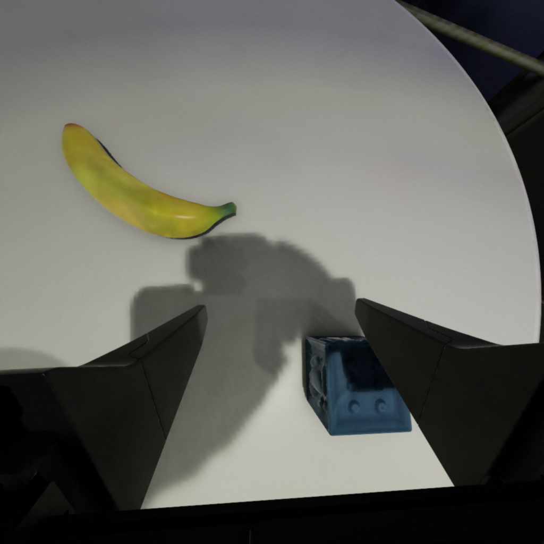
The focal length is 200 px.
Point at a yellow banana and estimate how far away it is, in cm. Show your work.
Position in the image: (171, 222)
Edges: (62, 153), (209, 227)
Size in the image = sqrt((209 - 62)^2 + (227 - 153)^2) = 165 px
Physical size: about 14.2 cm
Depth = focal length * physical size / size in the image = 200 * 14.2 / 165 = 17.2 cm
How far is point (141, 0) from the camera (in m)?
0.260
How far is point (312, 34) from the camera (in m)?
0.278
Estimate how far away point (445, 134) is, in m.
0.261
